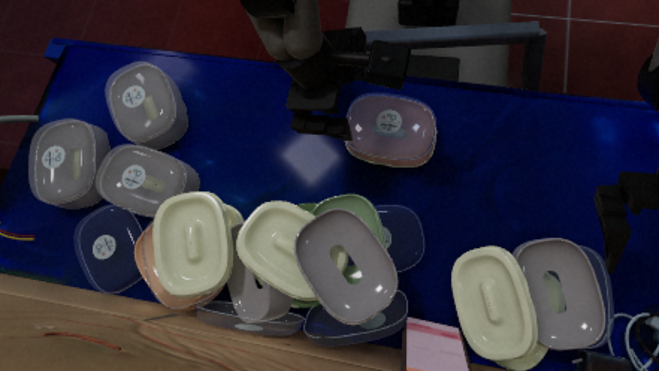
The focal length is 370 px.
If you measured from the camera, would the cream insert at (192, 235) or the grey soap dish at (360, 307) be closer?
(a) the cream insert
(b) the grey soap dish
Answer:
(b)
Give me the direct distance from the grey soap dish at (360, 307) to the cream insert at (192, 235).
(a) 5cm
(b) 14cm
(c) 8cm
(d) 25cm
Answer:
(d)
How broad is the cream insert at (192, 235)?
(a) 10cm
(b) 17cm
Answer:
(a)
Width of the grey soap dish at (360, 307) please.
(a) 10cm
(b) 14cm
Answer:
(a)
